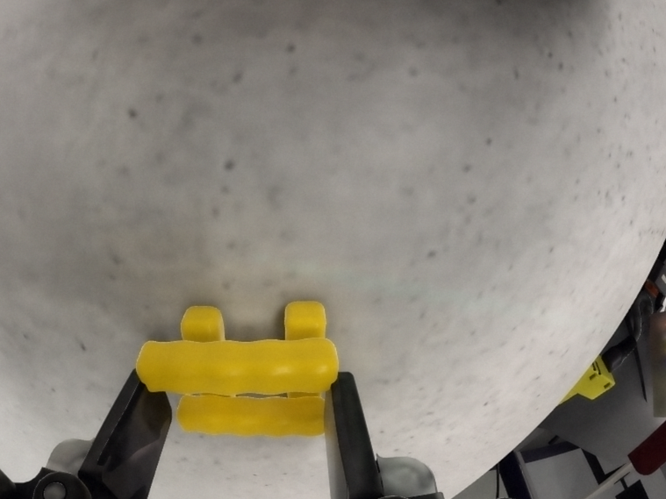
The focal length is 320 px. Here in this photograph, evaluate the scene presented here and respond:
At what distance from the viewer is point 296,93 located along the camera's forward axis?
68 mm

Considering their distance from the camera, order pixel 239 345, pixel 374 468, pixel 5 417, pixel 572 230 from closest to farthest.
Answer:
pixel 374 468, pixel 239 345, pixel 572 230, pixel 5 417

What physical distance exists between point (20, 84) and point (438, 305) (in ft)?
0.473

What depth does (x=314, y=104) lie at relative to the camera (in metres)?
0.069

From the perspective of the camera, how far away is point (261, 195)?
0.078m

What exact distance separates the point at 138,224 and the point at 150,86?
37mm

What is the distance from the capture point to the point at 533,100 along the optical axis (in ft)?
0.238

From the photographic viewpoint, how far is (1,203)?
6.4cm

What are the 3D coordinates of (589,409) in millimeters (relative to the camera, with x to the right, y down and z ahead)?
(395, 222, 336)

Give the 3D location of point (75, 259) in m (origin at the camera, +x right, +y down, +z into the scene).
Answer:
(-0.079, 0.001, 0.078)

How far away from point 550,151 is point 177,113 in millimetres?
102

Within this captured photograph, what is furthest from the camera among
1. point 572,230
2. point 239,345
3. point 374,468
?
point 572,230

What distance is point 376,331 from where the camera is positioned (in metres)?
0.102

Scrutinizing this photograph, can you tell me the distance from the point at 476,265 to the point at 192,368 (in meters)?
0.085

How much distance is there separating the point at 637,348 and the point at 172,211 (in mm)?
471

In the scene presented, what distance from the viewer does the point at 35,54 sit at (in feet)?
0.159

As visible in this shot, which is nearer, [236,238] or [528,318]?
[236,238]

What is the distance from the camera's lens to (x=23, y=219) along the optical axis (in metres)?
0.068

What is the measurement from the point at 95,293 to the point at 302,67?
0.299 feet

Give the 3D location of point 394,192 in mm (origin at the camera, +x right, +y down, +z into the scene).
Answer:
(16, -15, 81)

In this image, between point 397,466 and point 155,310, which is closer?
point 397,466

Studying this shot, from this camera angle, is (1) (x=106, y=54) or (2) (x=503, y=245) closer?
(1) (x=106, y=54)

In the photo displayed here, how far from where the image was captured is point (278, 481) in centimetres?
15.2
